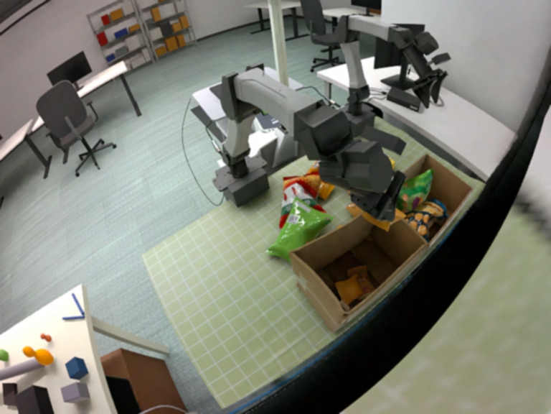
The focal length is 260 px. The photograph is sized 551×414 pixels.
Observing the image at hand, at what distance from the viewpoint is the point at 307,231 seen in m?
0.71

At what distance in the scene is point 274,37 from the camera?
755 mm

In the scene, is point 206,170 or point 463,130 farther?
point 206,170

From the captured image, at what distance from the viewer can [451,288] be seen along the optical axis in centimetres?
126.0

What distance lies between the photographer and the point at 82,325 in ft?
2.08

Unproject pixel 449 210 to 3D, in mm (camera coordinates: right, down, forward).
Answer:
(627, 12, 778)

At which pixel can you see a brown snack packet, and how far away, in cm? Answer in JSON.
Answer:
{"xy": [366, 289], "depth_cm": 64.8}

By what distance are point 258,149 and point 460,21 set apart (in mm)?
1478

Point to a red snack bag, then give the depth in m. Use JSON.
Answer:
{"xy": [294, 186], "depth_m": 0.824}

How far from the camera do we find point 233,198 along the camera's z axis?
34.36 inches

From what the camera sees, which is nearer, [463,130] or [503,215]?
[463,130]

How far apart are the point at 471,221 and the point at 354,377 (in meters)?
1.36

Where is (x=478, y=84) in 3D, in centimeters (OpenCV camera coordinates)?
(127.0, -76.6, 112.2)

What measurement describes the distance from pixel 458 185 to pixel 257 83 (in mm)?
707

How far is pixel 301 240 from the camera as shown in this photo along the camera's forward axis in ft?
2.33

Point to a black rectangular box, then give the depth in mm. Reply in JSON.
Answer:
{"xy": [413, 101], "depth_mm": 1134}

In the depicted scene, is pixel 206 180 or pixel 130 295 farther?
pixel 206 180

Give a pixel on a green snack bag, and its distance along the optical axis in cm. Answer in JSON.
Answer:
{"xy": [299, 234], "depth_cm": 71.2}

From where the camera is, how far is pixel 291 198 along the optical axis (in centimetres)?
81.4

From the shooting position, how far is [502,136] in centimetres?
97.3

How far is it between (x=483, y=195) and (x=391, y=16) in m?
1.49
